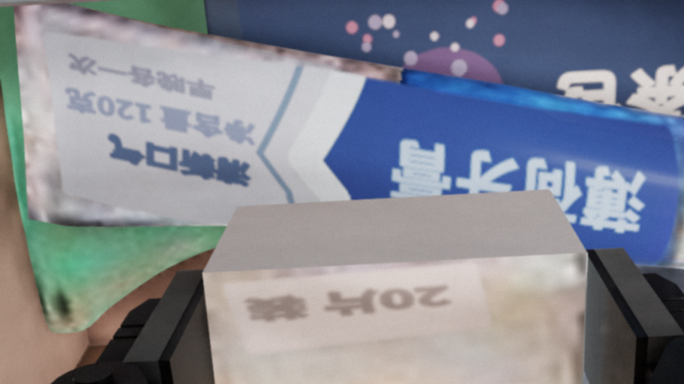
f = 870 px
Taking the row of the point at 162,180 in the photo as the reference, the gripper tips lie below it.
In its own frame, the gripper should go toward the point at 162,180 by 62 millimetres to the left and 1 millimetre up.
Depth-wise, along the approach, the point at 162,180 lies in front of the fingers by 79 millimetres.
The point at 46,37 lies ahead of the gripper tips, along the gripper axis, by 86 millimetres.
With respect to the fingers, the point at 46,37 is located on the left.
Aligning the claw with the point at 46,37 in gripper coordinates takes 90 millimetres to the left and 37 millimetres up.
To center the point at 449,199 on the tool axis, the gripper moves 9 millimetres to the right and 16 millimetres up.
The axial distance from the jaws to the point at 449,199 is 17 millimetres.
